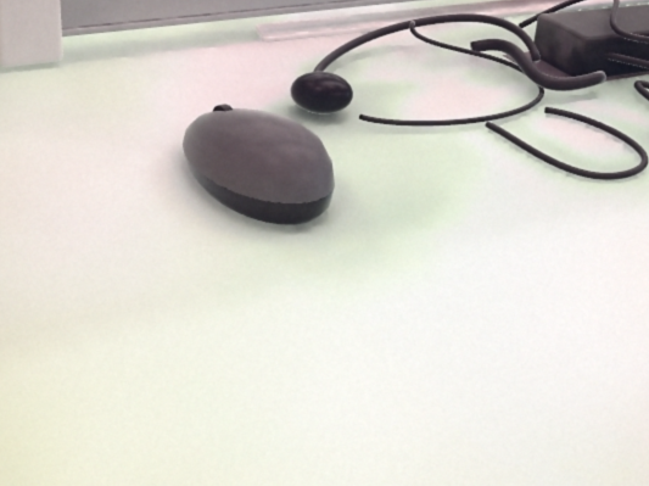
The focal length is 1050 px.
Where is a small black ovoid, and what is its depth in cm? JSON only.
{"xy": [320, 94], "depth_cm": 62.5}
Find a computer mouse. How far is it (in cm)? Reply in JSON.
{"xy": [242, 166], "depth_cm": 51.4}
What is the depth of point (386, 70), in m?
0.719
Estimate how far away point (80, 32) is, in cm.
67.5
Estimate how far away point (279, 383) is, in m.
0.416
